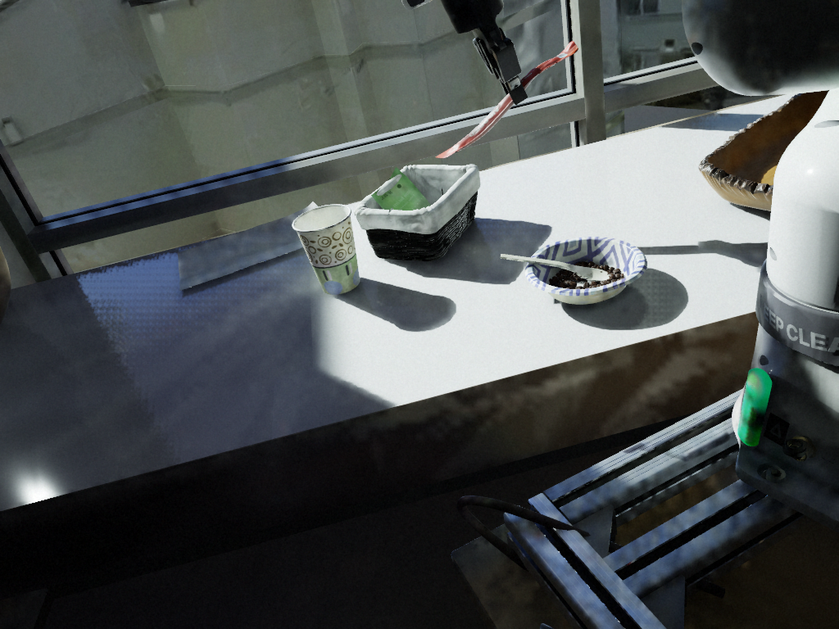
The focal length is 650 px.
larger camera distance the rectangular sheet or the patterned paper cup = The rectangular sheet.
length estimate for the patterned paper cup = 13.4 centimeters.
distance from camera to the spoon = 86.3 centimeters.
range the spoon at 578,271 to the patterned bowl at 602,248 = 5.2 centimeters.
estimated width of the patterned paper cup = 7.3 centimeters.
